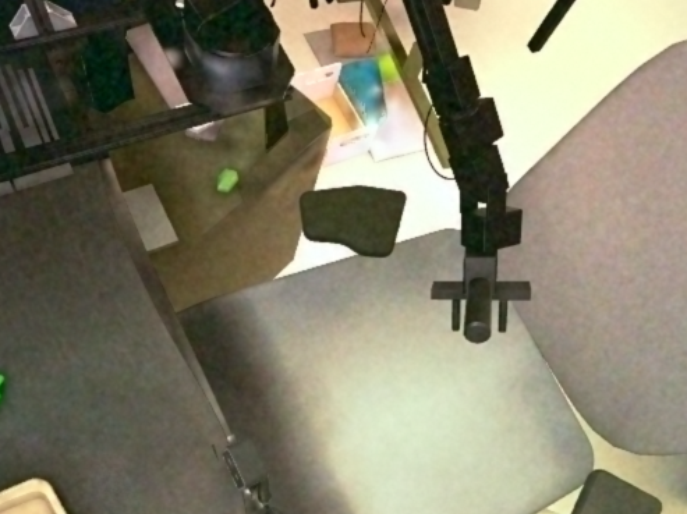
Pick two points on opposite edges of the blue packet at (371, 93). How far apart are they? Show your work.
Real span ≈ 11.3 cm
Edge pixels: (348, 98), (384, 91)
Apparent span = √((384 - 348)² + (98 - 91)²) = 37 px
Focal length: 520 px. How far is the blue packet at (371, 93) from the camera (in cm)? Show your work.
Depth = focal length × real span / apparent span = 520 × 11.3 / 37 = 158.8 cm
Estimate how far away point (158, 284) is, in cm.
59.7
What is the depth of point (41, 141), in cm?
62.5
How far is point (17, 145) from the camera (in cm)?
61.9
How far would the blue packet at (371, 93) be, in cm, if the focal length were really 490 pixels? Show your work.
Depth = focal length × real span / apparent span = 490 × 11.3 / 37 = 149.6 cm
